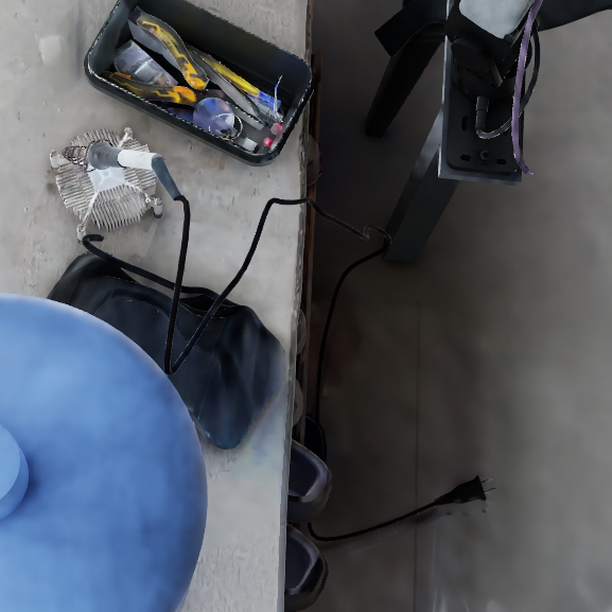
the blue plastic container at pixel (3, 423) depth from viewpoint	1.04 m
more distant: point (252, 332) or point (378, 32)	point (378, 32)
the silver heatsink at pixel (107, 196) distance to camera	1.48 m
